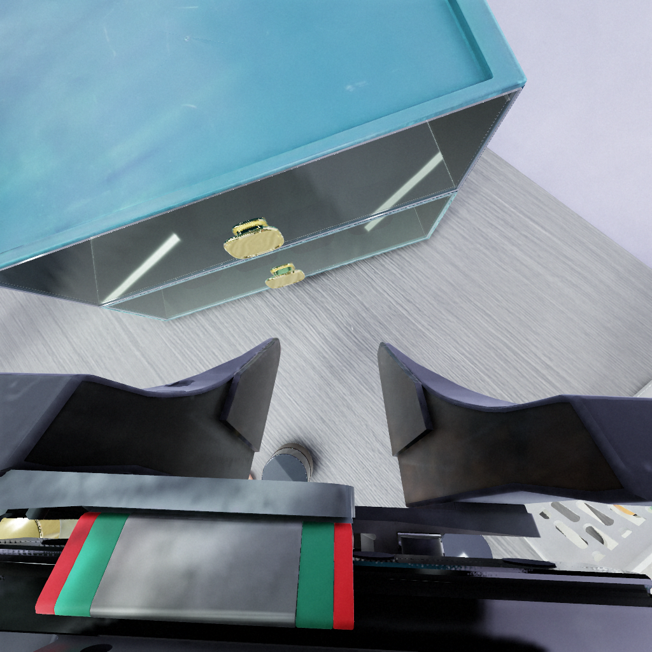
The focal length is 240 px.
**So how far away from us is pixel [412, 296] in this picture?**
I'd say 27.5 centimeters.

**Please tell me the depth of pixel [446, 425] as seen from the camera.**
6.9 centimeters, roughly.

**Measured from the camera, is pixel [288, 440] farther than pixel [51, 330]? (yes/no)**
No.

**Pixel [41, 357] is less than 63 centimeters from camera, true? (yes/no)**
Yes.

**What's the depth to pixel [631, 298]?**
25.0 centimeters.

